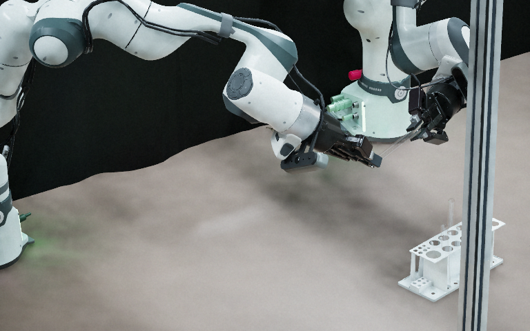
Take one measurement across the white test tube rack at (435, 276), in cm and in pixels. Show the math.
Actual size: about 12.0 cm
Edge pixels: (423, 242), (451, 292)
Size in pixels = sqrt((451 - 423)^2 + (292 - 242)^2) = 57 px
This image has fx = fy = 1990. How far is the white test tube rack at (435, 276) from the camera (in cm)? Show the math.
Depth = focal length * actual size / size in pixels = 1990 * 12.0 / 57 = 418.9 cm
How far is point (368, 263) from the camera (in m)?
4.255
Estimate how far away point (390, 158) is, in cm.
467.5
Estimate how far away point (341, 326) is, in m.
4.038
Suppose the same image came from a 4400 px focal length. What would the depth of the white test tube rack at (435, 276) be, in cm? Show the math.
Depth = focal length * actual size / size in pixels = 4400 * 12.0 / 57 = 926.3 cm
